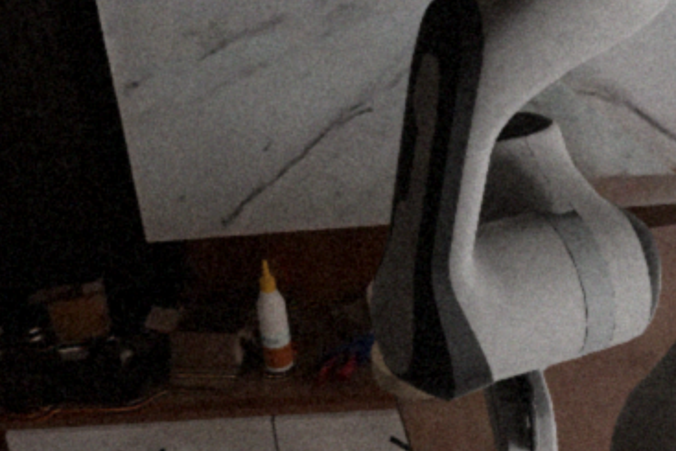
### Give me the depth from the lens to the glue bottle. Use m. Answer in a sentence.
The photo places the glue bottle at a depth of 2.03 metres.

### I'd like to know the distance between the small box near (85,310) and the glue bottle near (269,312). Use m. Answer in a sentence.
The 3D distance between the small box near (85,310) and the glue bottle near (269,312) comes to 0.44 metres.

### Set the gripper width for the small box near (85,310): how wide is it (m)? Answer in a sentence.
From the image, the width of the small box near (85,310) is estimated at 0.12 metres.

